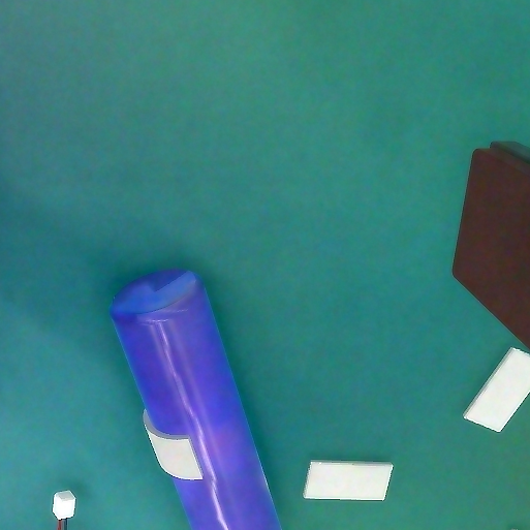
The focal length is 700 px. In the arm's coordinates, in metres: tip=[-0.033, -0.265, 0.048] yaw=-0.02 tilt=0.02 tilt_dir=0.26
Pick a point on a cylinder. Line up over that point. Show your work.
Cylinder: at (201, 403)
Spot straight below the gripper: (125, 152)
Error right in the picture ≈ 0.014 m
Error up in the picture ≈ -0.043 m
Picture right, in the arm's axes = (cos(yaw), sin(yaw)) = (cos(-0.02), sin(-0.02)) = (1.000, -0.020)
Picture up, in the arm's axes = (-sin(yaw), cos(yaw)) = (0.020, 1.000)
Move = error right * picture right + error up * picture up = 0.014 * (1.000, -0.020) + (-0.043) * (0.020, 1.000) = (0.013, -0.043) m
Target = tip + move = (-0.033, -0.265) + (0.013, -0.043) = (-0.020, -0.308) m
Length of the move = sqrt(0.013^2 + (-0.043)^2) = 0.045 m
Lined up already (within 0.02 m)? 0.045 >= 0.02, so no
